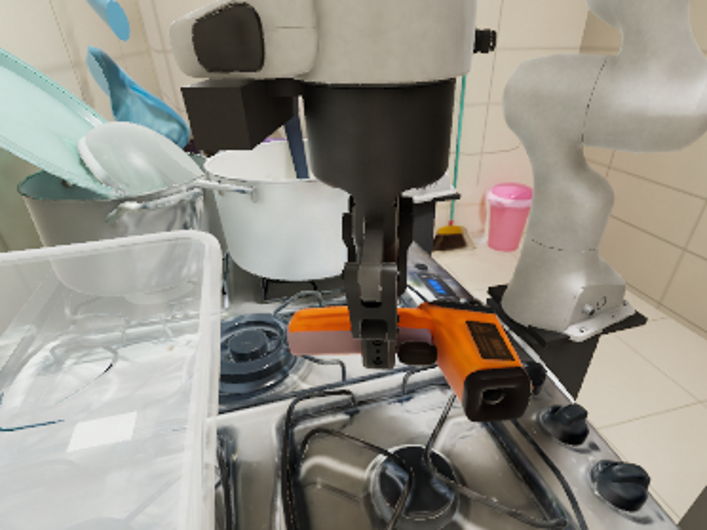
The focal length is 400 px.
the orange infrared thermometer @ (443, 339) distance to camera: 24.9 centimetres
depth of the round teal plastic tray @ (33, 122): 56.5 centimetres
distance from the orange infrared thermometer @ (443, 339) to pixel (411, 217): 8.2 centimetres
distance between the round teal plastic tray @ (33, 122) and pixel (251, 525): 57.4 centimetres
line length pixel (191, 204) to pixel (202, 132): 45.1 centimetres
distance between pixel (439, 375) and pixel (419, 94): 37.3 centimetres
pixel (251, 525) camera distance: 33.0 centimetres
